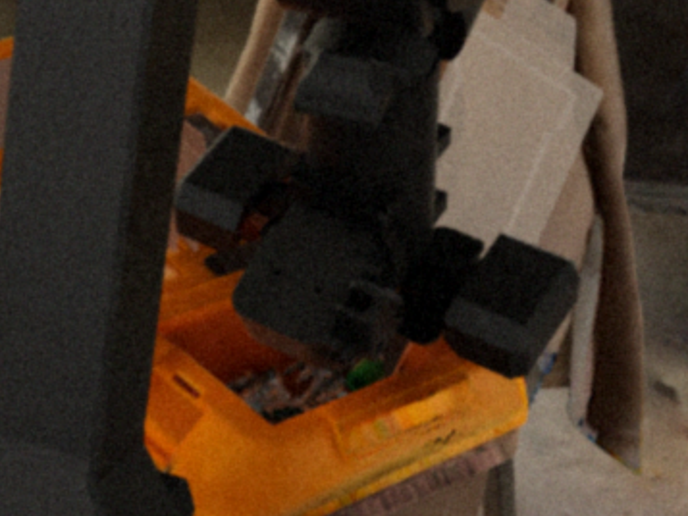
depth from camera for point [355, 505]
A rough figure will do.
82 centimetres
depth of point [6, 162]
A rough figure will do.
47 centimetres
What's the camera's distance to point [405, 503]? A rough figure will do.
84 centimetres
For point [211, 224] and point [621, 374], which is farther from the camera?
Point [621, 374]
